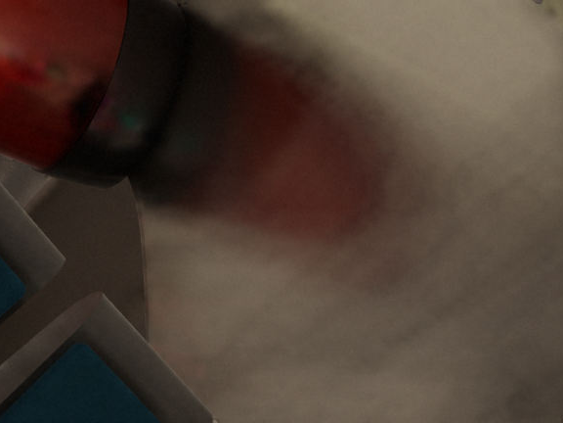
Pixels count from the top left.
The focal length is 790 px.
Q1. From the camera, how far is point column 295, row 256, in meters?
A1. 0.329 m.

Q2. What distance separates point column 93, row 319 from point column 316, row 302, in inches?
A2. 8.3 in.

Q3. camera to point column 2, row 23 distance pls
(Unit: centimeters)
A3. 41.1 cm.

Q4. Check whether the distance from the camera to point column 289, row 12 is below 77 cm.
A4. Yes.

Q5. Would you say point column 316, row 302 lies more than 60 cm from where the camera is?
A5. No.

